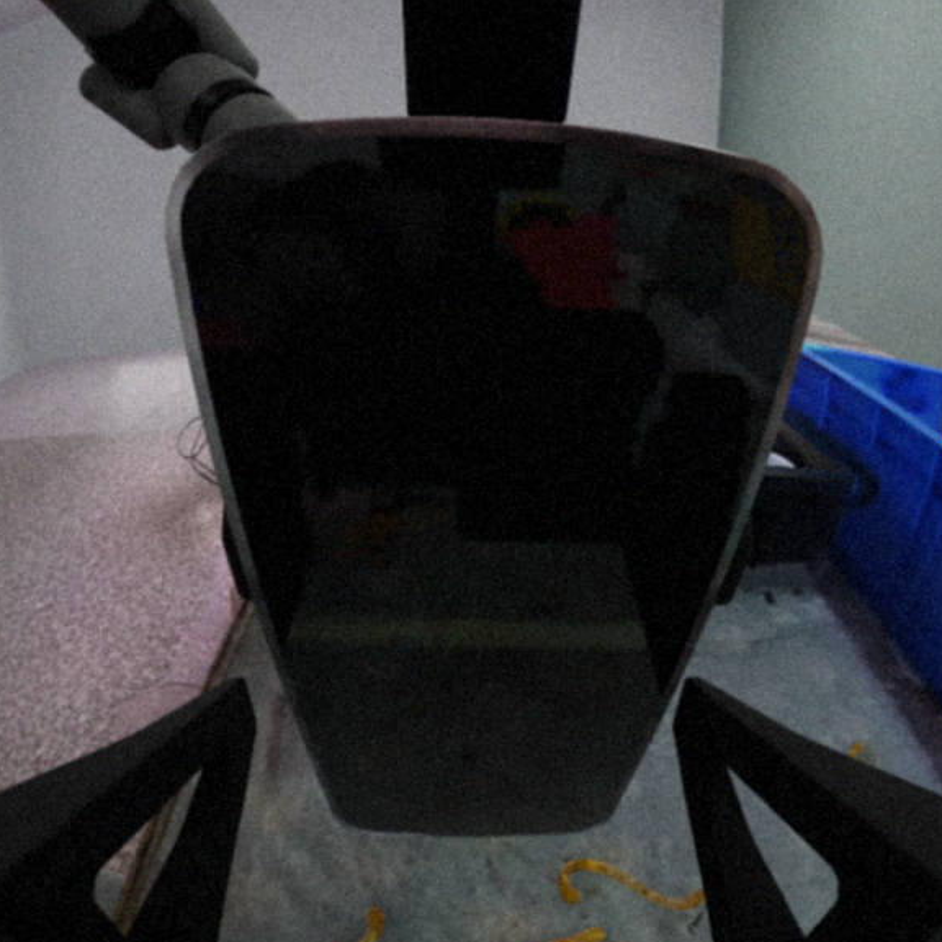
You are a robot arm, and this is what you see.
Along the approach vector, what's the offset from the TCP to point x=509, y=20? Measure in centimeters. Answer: I'd say 5.5 centimeters.
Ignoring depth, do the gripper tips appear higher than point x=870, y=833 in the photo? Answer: Yes.
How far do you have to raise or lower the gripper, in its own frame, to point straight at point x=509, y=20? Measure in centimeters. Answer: The gripper should go 14.4 centimeters up.
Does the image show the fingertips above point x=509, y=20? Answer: No.
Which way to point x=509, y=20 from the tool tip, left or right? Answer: Right, judging by the image.
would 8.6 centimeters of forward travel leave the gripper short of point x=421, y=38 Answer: No.
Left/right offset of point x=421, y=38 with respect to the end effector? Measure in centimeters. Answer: Best guess: 1.0 centimeters left.
